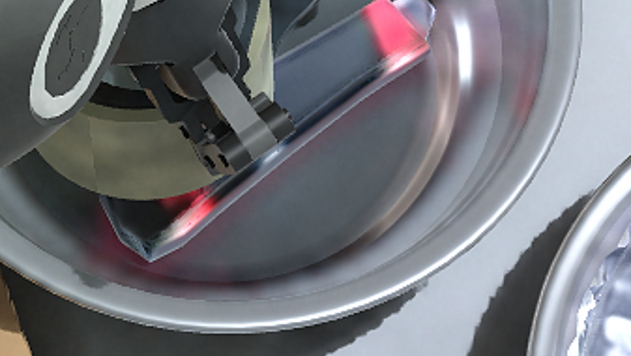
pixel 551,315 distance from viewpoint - 1.6 meters
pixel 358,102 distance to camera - 1.7 meters
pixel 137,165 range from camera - 1.6 meters
